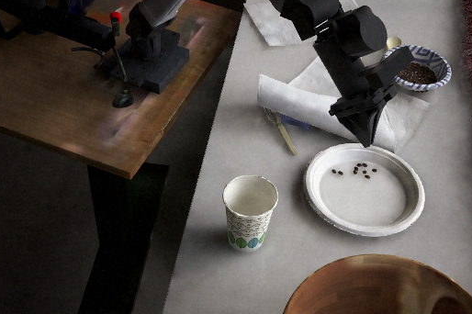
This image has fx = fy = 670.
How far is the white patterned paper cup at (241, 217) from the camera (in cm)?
115.2
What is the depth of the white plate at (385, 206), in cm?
121.0
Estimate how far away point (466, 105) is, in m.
1.449
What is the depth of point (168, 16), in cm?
135.9
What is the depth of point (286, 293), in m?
1.084
